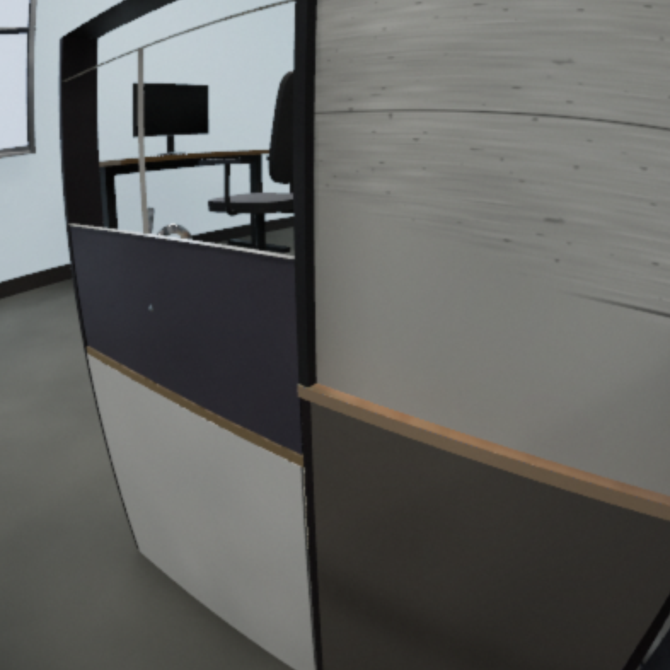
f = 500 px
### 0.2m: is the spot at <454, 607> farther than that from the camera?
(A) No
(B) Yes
B

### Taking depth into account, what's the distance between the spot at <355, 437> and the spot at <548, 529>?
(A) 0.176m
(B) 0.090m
A

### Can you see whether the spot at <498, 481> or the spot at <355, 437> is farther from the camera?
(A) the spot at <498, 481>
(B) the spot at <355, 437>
B

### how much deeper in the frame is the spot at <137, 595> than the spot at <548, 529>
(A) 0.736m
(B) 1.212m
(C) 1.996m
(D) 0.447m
D

